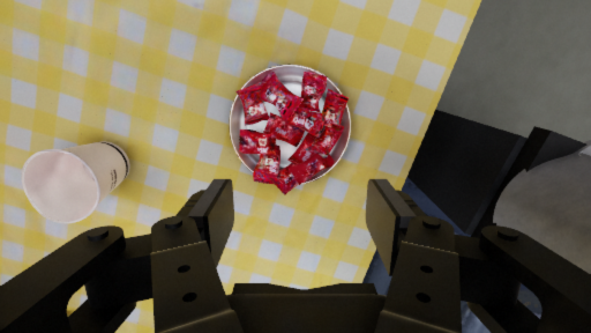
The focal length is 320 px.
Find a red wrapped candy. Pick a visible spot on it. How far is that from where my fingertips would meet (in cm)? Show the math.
Where the fingertips would meet: at (300, 202), depth ≈ 13.6 cm
Red wrapped candy: at (270, 83), depth ≈ 34.9 cm
Forward = object depth − fingertip depth = 34.9 − 13.6 = 21.3 cm
Right of the fingertips ≈ -2.9 cm
Down from the fingertips ≈ -10.5 cm
Straight-line distance = √(forward² + right² + down²) = √(21.3² + (-2.9)² + (-10.5)²) = 23.9 cm
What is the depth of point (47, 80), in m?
0.361
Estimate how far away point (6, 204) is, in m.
0.406
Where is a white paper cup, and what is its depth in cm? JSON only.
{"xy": [85, 169], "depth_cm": 38.6}
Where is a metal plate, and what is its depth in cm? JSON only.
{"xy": [233, 128], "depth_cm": 36.5}
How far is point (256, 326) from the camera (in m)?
0.058
